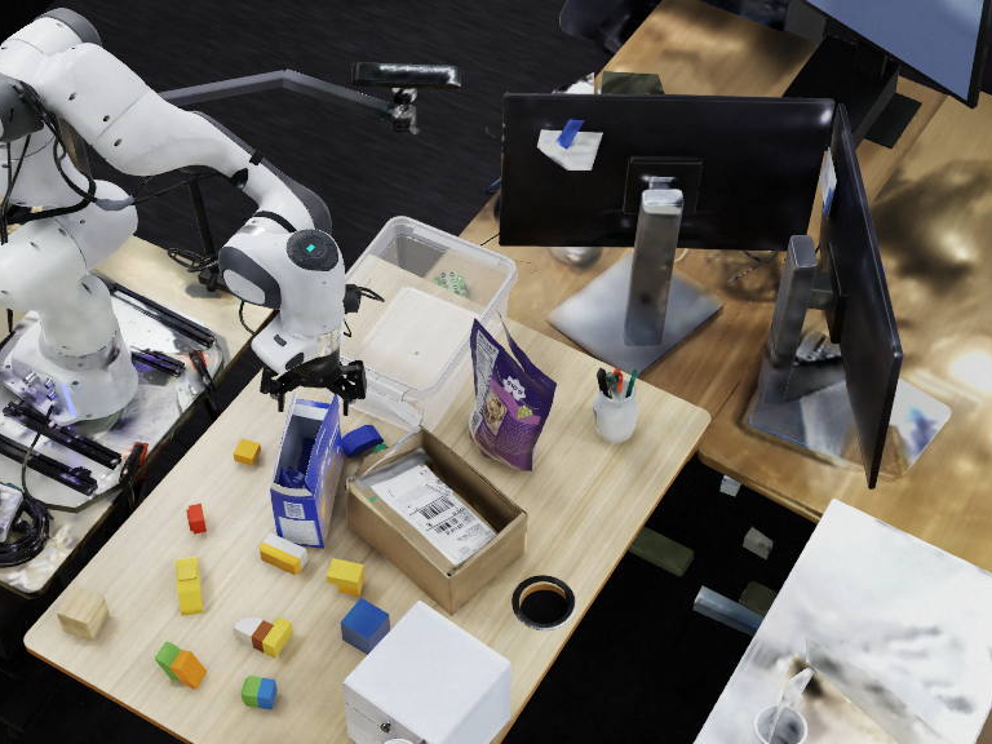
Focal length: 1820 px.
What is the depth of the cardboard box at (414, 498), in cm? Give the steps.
Actual size ~ 26.6 cm
Edges: (366, 455), (499, 574)
Size in the image = sqrt((499 - 366)**2 + (574 - 455)**2) = 178 px
Depth = focal length * actual size / size in the image = 1820 * 26.6 / 178 = 272.0 cm
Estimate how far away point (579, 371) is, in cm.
298.4
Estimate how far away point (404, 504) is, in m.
2.699
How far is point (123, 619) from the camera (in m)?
2.669
